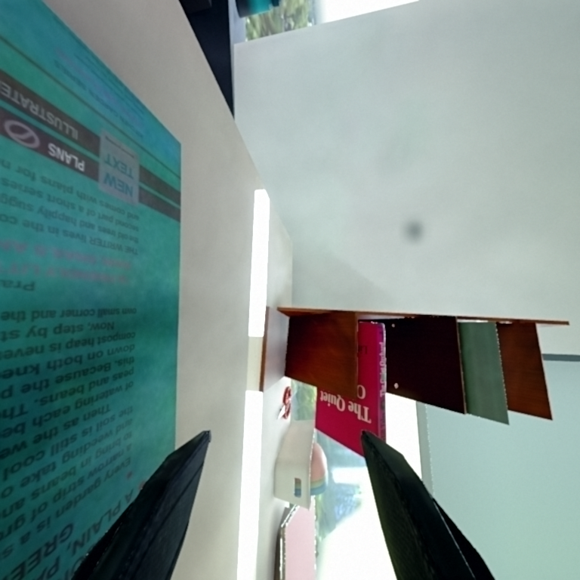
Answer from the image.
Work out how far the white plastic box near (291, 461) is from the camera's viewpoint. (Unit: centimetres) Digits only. 52.8
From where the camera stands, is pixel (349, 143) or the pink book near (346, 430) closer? pink book near (346, 430)
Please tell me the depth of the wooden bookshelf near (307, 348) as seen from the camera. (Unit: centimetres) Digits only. 53.4
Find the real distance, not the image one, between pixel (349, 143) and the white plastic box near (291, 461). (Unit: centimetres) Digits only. 132.5
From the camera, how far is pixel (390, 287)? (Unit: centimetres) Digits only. 95.0
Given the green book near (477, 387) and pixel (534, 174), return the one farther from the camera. pixel (534, 174)
